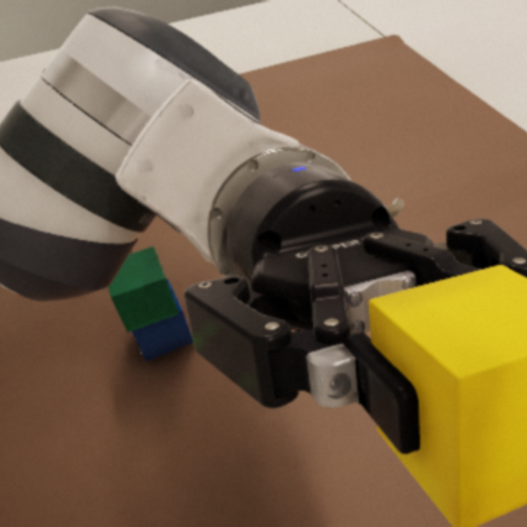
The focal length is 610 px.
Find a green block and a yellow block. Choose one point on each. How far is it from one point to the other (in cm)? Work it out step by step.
Green block: at (145, 300), depth ≈ 53.8 cm
Yellow block: at (476, 368), depth ≈ 14.3 cm
Gap in the image plane ≈ 21.1 cm
Depth gap = 53.8 - 14.3 = 39.5 cm
Straight-line distance = √(gap in the image plane² + depth gap²) = √(21.1² + 39.5²) = 44.8 cm
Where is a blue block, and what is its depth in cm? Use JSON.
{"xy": [173, 327], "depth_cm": 57.8}
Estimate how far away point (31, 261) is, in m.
0.33
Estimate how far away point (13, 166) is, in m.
0.32
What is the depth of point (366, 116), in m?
0.91
